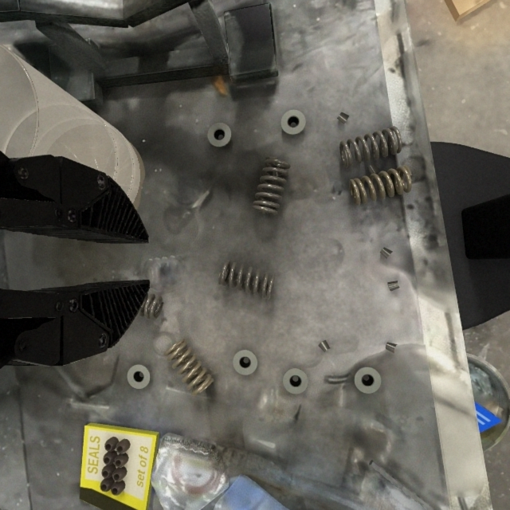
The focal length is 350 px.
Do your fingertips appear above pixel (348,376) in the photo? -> yes
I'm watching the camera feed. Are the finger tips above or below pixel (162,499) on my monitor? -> above
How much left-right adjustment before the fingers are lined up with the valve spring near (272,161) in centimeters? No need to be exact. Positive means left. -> -7
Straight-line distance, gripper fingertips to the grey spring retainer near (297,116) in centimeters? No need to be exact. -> 24
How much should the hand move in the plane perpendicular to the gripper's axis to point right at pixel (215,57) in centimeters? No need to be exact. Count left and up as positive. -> [-1, +21]
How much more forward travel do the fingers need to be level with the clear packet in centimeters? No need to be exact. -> 16
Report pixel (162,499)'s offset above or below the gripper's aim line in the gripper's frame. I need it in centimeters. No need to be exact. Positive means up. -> -23
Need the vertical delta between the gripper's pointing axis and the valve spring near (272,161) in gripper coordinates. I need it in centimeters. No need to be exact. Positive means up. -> +10
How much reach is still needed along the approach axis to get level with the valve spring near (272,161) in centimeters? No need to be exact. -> 15
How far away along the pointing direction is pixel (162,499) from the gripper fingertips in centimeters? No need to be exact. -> 16
